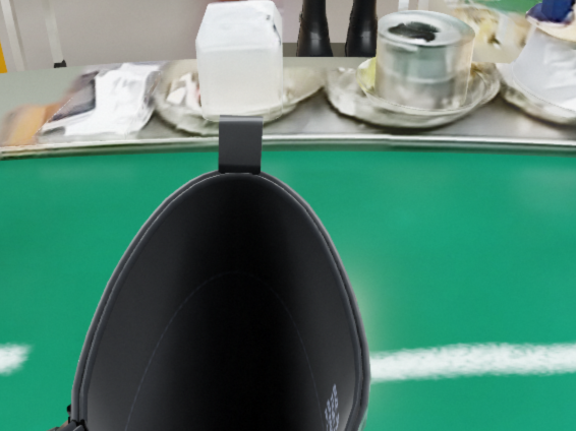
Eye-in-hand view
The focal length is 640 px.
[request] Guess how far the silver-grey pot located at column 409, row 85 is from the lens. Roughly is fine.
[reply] Around 84 cm.
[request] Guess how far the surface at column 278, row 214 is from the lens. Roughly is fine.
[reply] Around 17 cm.
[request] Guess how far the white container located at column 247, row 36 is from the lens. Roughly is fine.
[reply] Around 77 cm.
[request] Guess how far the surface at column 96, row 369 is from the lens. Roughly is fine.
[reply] Around 12 cm.
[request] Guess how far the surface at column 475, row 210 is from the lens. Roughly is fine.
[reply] Around 73 cm.
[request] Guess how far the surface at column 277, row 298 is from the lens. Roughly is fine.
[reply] Around 18 cm.
